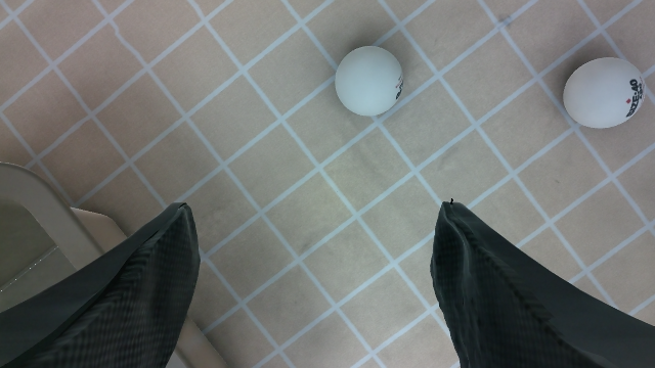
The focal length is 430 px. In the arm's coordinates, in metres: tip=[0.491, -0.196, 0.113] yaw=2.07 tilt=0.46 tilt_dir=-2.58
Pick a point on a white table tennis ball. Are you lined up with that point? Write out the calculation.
White table tennis ball: pixel (359, 82)
Going straight down, the gripper lands at: (332, 187)
Gap right in the image ≈ 0.016 m
Gap up in the image ≈ 0.060 m
Image right, in the arm's axes = (cos(yaw), sin(yaw)) = (cos(2.07), sin(2.07)) = (-0.479, 0.878)
Image up, in the arm's axes = (-sin(yaw), cos(yaw)) = (-0.878, -0.479)
Move = gap right × image right + gap up × image up = 0.016 × (-0.479, 0.878) + 0.060 × (-0.878, -0.479) = (-0.060, -0.015) m
New position = tip + move = (0.491, -0.196) + (-0.060, -0.015) = (0.431, -0.211) m
Length of the move = √((-0.060)² + (-0.015)²) = 0.062 m
Lined up (within 0.02 m)? 0.062 ≥ 0.02, so no
